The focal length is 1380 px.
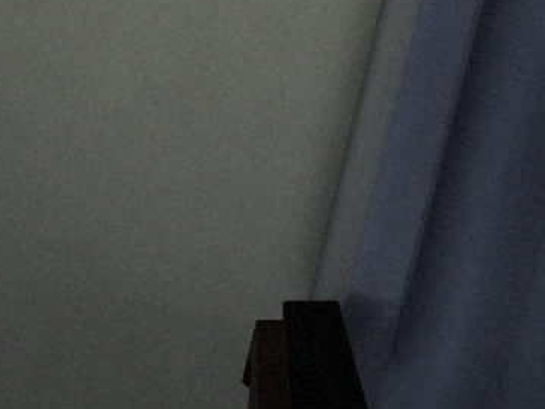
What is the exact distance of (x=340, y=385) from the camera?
0.089m

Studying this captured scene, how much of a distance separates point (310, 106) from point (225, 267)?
0.102 feet

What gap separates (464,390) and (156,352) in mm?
54

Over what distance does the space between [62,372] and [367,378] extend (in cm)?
5.3

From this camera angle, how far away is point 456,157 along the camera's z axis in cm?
23.3

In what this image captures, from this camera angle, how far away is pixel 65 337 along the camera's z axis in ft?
0.780

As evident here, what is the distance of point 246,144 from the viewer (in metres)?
0.234

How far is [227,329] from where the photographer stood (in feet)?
0.782

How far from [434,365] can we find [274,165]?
1.74 inches

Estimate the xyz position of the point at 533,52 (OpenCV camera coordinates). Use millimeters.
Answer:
(43, -25, 232)

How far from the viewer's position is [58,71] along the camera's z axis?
0.232 metres

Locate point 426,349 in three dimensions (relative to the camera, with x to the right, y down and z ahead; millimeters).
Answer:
(27, 25, 237)

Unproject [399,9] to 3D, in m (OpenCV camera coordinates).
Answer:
(0.020, -0.030, 0.219)

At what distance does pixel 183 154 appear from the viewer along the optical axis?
9.22 inches

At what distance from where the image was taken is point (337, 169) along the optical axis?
235 millimetres

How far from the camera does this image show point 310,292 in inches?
9.33
